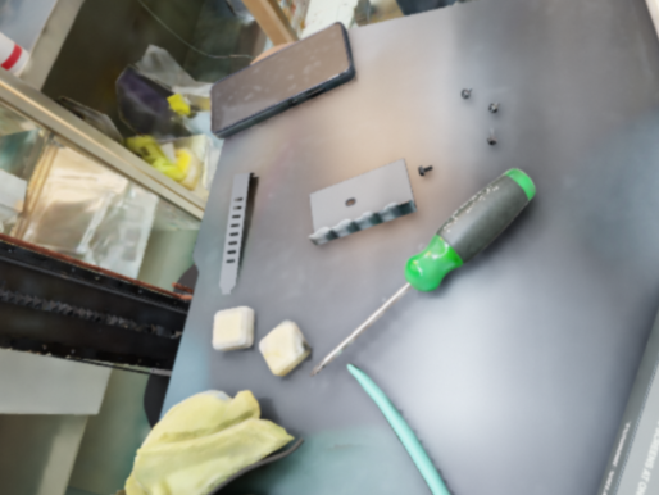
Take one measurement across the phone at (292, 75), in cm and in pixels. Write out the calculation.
Actual size ≈ 16.8 cm
Opposite edges: (210, 117), (351, 47)
Size in pixels = √((351 − 210)² + (117 − 47)²) = 157 px
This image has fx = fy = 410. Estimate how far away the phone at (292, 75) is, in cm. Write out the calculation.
Distance = focal length × actual size ÷ size in pixels = 410 × 16.8 ÷ 157 = 43.9 cm
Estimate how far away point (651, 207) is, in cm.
26.8
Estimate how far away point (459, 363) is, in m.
0.278
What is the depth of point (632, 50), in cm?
30.9
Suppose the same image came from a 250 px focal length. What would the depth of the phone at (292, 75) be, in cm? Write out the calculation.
Distance = focal length × actual size ÷ size in pixels = 250 × 16.8 ÷ 157 = 26.8 cm
